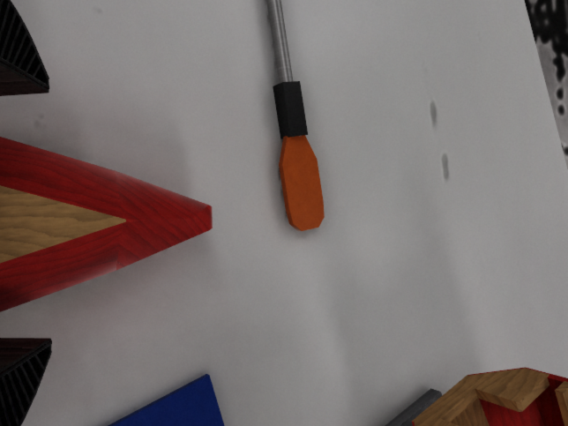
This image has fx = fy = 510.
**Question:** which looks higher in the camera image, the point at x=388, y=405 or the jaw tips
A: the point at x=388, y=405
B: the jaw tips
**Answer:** B

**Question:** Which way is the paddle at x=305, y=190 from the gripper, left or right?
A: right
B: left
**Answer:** A

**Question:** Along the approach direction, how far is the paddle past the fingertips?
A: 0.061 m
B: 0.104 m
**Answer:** B

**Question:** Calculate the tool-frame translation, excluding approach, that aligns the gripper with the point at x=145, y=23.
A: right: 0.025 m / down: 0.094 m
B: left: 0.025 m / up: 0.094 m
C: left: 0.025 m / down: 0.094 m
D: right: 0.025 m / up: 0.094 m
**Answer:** D

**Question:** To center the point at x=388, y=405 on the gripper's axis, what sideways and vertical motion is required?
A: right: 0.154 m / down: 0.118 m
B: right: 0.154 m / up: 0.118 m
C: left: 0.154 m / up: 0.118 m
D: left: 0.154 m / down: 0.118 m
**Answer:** A

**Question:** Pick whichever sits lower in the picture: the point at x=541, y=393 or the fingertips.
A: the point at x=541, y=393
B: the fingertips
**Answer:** A

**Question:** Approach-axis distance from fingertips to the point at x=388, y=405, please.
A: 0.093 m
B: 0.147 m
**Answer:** B

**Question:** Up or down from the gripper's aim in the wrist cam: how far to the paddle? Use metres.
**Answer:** Up: 0.012 m

